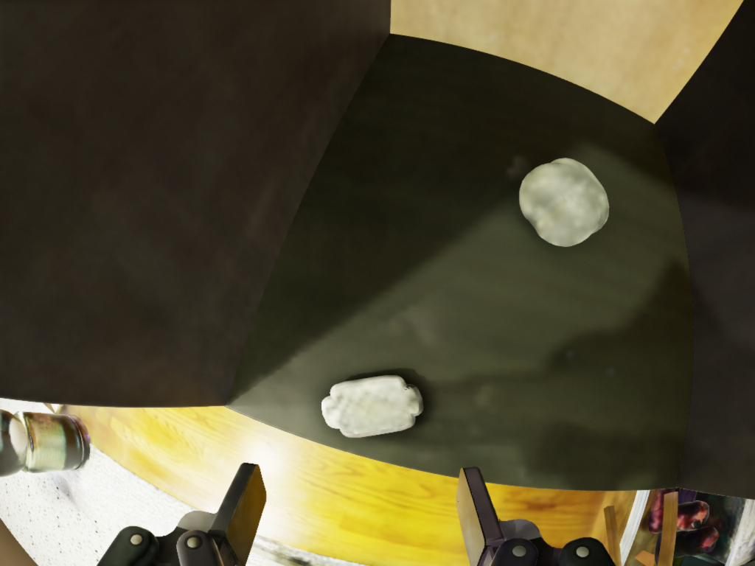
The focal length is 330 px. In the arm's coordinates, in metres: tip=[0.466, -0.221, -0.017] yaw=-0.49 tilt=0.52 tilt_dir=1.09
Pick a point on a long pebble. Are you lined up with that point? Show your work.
Long pebble: pixel (354, 414)
Spot straight below the gripper: (365, 449)
Offset right in the image ~ -0.005 m
Offset up in the image ~ 0.021 m
Image right, in the arm's axes = (cos(yaw), sin(yaw)) = (cos(-0.49), sin(-0.49)) = (0.882, -0.471)
Image up, in the arm's axes = (-sin(yaw), cos(yaw)) = (0.471, 0.882)
Move = offset right * image right + offset up * image up = -0.005 * (0.882, -0.471) + 0.021 * (0.471, 0.882) = (0.005, 0.021) m
Target = tip + move = (0.466, -0.221) + (0.005, 0.021) = (0.471, -0.200) m
Length of the move = sqrt(0.005**2 + 0.021**2) = 0.022 m
Lined up (within 0.02 m)? 0.022 >= 0.02, so no
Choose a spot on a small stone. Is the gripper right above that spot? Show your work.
Small stone: pixel (556, 205)
Spot straight below the gripper: (365, 449)
Offset right in the image ~ 0.118 m
Offset up in the image ~ 0.139 m
Image right, in the arm's axes = (cos(yaw), sin(yaw)) = (cos(-0.49), sin(-0.49)) = (0.882, -0.471)
Image up, in the arm's axes = (-sin(yaw), cos(yaw)) = (0.471, 0.882)
Move = offset right * image right + offset up * image up = 0.118 * (0.882, -0.471) + 0.139 * (0.471, 0.882) = (0.170, 0.067) m
Target = tip + move = (0.466, -0.221) + (0.170, 0.067) = (0.636, -0.154) m
Length of the move = sqrt(0.170**2 + 0.067**2) = 0.183 m
Lined up (within 0.02 m)? 0.183 >= 0.02, so no
